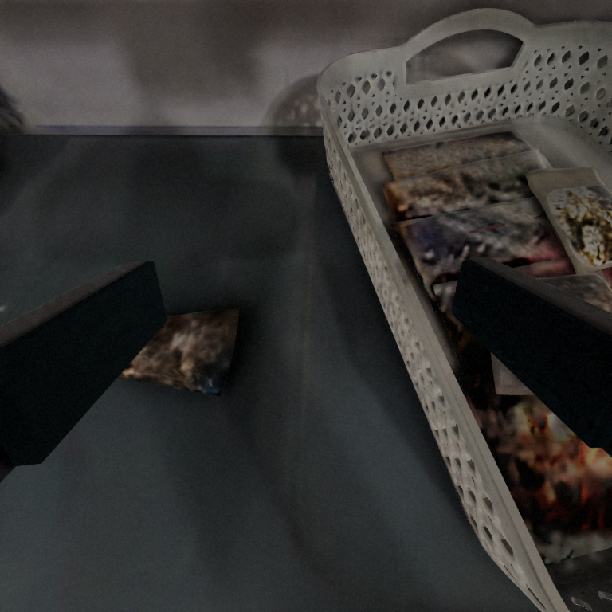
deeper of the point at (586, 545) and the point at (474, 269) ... the point at (586, 545)
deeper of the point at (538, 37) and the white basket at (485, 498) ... the point at (538, 37)
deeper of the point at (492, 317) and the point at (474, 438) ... the point at (474, 438)
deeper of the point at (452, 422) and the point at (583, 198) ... the point at (583, 198)
